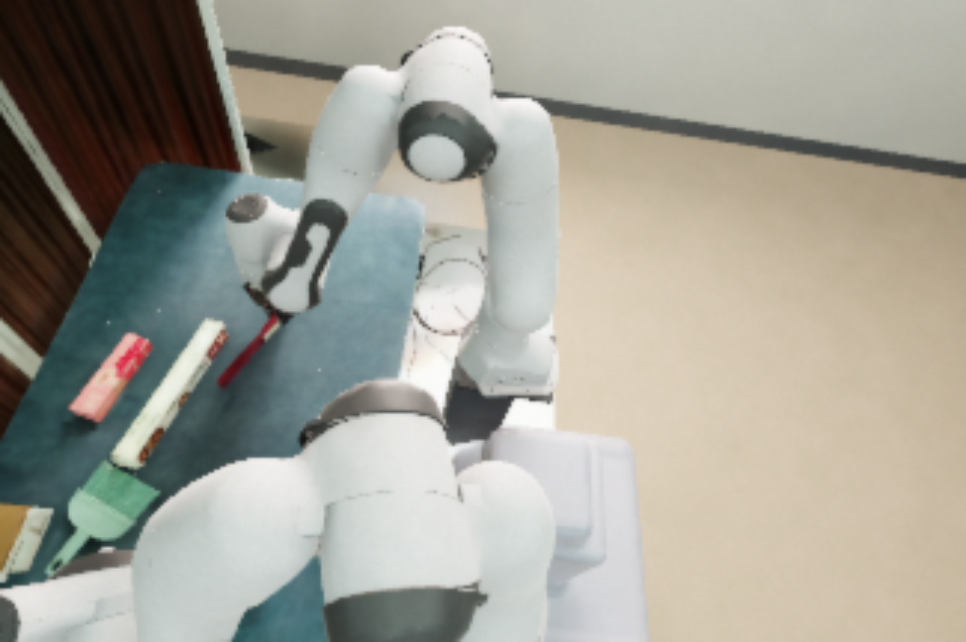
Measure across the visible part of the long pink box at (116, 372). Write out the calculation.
Actual size ≈ 18.0 cm
Opposite edges: (84, 416), (141, 339)
Apparent size = sqrt((141 - 84)^2 + (416 - 339)^2) = 96 px
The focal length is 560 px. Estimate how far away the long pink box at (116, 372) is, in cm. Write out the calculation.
Depth = focal length * actual size / apparent size = 560 * 18.0 / 96 = 105.0 cm
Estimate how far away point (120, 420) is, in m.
1.098
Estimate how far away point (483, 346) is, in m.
1.125
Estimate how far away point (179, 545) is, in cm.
40.0
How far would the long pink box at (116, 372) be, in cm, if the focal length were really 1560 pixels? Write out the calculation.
Depth = focal length * actual size / apparent size = 1560 * 18.0 / 96 = 292.5 cm
